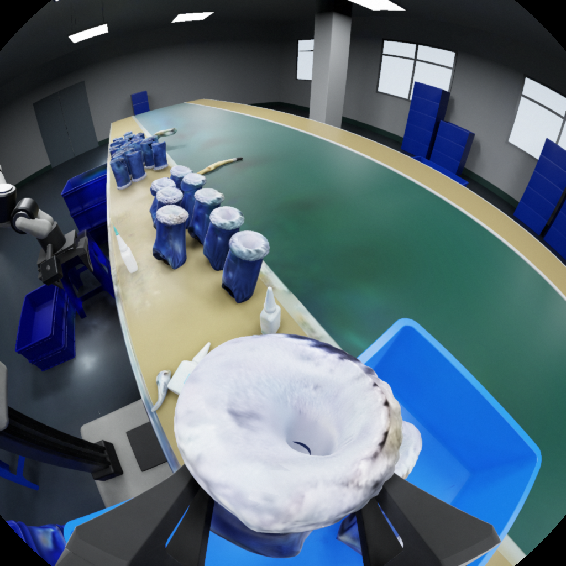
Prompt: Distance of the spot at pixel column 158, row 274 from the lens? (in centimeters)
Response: Around 65.9 centimeters.

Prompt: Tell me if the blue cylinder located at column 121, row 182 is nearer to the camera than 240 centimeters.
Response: Yes.

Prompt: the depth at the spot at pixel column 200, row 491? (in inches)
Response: Around 3.0 inches.

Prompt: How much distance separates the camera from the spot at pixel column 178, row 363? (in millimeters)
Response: Around 487 millimeters.

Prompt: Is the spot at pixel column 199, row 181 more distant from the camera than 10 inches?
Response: Yes.

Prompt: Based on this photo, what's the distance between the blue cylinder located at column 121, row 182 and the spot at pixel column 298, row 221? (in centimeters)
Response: Around 94.4 centimeters.

